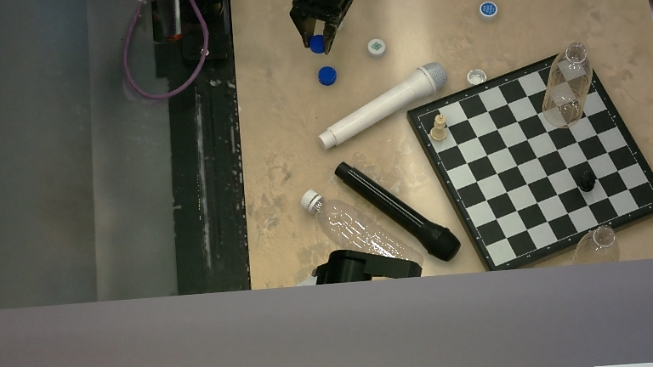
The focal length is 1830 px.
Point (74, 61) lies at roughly ten feet from the camera.
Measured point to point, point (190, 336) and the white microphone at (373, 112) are four feet apart.
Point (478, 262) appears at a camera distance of nine feet.
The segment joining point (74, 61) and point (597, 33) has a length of three feet.
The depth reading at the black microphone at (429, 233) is nine feet.
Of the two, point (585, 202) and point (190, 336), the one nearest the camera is point (190, 336).
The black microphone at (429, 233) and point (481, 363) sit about three feet from each other.
